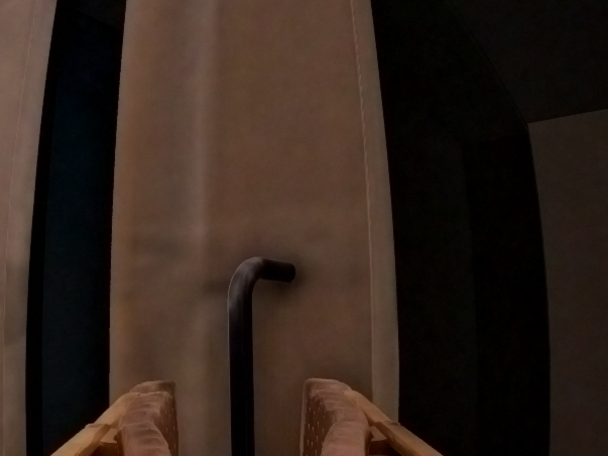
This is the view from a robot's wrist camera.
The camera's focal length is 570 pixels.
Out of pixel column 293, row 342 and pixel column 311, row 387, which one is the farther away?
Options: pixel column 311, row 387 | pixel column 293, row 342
pixel column 293, row 342
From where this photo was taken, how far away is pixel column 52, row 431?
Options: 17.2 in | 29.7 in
17.2 in
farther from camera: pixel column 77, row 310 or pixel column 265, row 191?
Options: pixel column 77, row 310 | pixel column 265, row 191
pixel column 77, row 310
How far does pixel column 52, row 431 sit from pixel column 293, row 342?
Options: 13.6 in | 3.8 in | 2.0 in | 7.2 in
13.6 in
